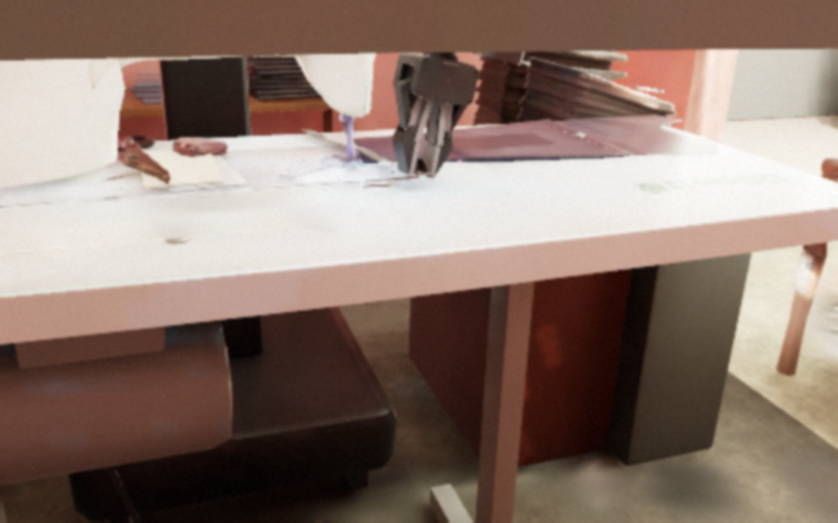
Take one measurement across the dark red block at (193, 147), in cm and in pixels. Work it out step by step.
True size ≈ 6.7 cm
Endpoints: (173, 147), (227, 147)
Apparent size = 227 - 173 = 54 px
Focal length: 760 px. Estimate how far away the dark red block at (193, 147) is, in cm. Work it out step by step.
Distance = focal length * true size / apparent size = 760 * 6.7 / 54 = 94.3 cm
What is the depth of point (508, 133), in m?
1.16
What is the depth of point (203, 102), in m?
1.36
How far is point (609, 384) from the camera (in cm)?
160.1
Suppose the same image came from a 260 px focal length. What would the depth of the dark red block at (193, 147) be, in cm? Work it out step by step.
Distance = focal length * true size / apparent size = 260 * 6.7 / 54 = 32.3 cm
